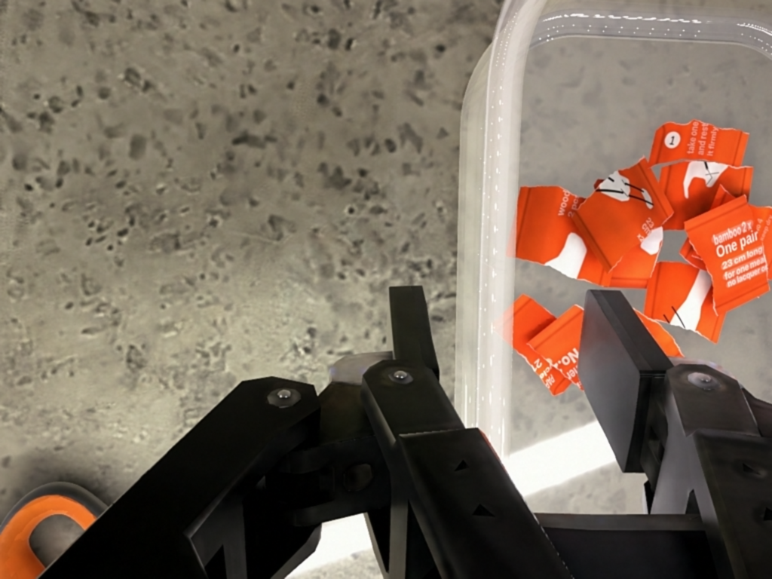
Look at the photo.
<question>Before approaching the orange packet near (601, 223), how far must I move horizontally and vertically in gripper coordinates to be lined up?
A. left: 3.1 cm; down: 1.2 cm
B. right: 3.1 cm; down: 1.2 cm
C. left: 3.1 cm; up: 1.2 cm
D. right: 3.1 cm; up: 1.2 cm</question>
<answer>D</answer>
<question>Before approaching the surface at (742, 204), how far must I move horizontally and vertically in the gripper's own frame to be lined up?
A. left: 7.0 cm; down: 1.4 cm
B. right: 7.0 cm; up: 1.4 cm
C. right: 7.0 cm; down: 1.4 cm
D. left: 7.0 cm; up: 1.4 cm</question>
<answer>B</answer>
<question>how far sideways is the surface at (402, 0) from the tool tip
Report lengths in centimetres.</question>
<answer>Left: 1.9 cm.</answer>
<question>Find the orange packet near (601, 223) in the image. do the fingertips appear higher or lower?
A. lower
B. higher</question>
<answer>A</answer>
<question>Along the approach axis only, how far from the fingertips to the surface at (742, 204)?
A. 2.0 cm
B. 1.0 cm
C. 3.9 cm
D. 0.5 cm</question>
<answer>C</answer>
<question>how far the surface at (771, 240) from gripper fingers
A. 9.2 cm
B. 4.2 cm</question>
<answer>A</answer>
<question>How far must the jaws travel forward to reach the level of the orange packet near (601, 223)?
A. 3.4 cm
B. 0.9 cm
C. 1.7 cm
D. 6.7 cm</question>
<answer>A</answer>
